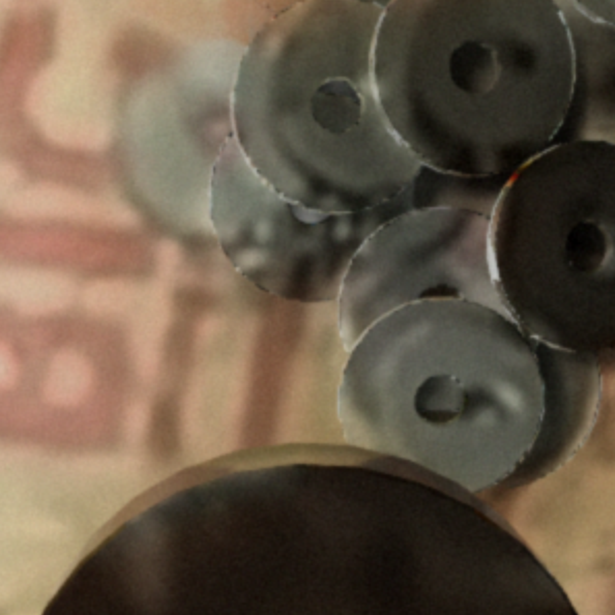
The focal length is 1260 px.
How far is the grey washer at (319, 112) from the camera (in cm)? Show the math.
True span ≈ 2.8 cm
Opposite edges: (292, 4), (345, 213)
Span in the image = √((345 − 292)² + (213 − 4)²) = 216 px
Distance = focal length × true span / span in the image = 1260 × 2.8 / 216 = 16.3 cm
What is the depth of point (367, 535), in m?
0.089
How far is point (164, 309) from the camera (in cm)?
17.5
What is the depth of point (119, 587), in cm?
9.0
